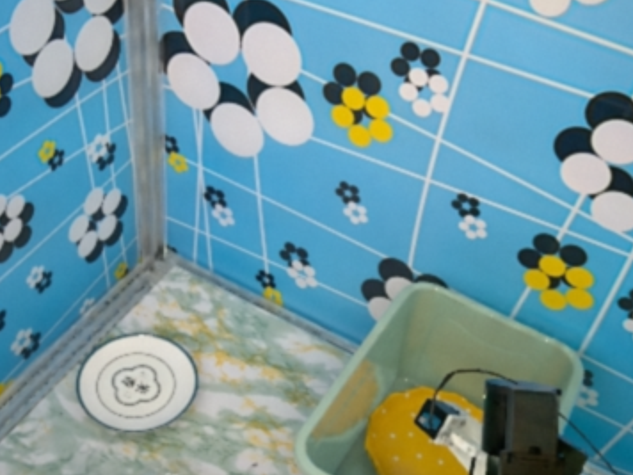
(1) Report the depth value at the white plate at (x=114, y=383). Use a full sentence.
Solution: The depth of the white plate at (x=114, y=383) is 120.9 centimeters.
(2) Give the 3D distance separating pixel (x=9, y=468) and the white plate at (x=114, y=383). Use a full sentence.
Solution: The white plate at (x=114, y=383) lies at a distance from pixel (x=9, y=468) of about 19.3 centimeters.
(3) Checking: how far is pixel (x=379, y=434) from my camera right now? Use a full sentence.
Solution: Pixel (x=379, y=434) has a depth from the camera of 119.3 centimeters.
